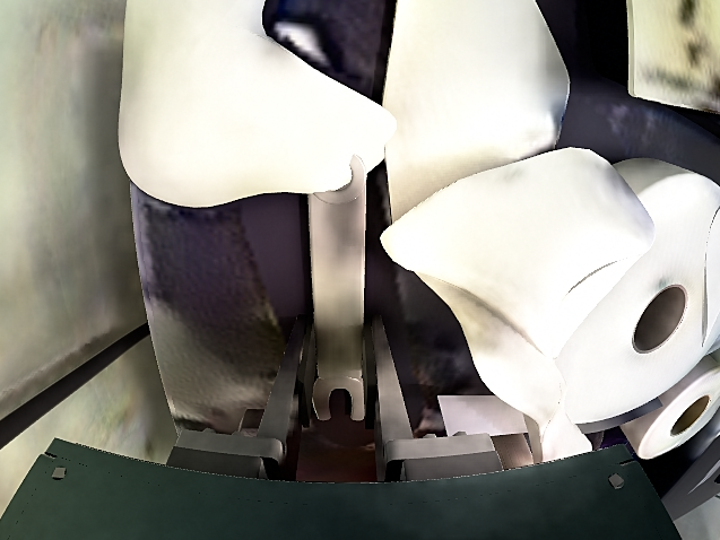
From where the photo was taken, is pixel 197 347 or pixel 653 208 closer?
pixel 653 208

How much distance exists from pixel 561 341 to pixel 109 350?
1.208 feet

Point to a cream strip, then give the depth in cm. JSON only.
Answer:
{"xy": [667, 53], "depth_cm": 7.4}

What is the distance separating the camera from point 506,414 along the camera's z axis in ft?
0.522

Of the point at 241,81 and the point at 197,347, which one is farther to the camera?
the point at 197,347

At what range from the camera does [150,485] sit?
0.060 m

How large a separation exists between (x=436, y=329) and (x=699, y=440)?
10.44 inches

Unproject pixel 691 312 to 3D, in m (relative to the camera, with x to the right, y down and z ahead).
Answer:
(0.157, 0.020, 0.121)

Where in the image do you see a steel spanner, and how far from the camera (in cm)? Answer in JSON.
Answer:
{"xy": [345, 356], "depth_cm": 14.9}

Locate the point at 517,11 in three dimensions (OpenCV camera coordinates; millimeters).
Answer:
(53, -86, 92)

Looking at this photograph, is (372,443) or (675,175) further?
(372,443)

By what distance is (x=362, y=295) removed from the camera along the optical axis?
137 millimetres

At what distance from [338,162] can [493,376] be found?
8.5cm

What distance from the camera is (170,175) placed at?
0.108m

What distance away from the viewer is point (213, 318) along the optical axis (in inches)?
5.74

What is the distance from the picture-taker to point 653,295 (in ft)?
0.377

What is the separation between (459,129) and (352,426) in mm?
150

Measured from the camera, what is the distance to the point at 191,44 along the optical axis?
0.087 meters

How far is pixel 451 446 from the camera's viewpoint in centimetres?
7.9

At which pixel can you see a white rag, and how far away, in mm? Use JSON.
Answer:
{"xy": [275, 122], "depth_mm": 102}
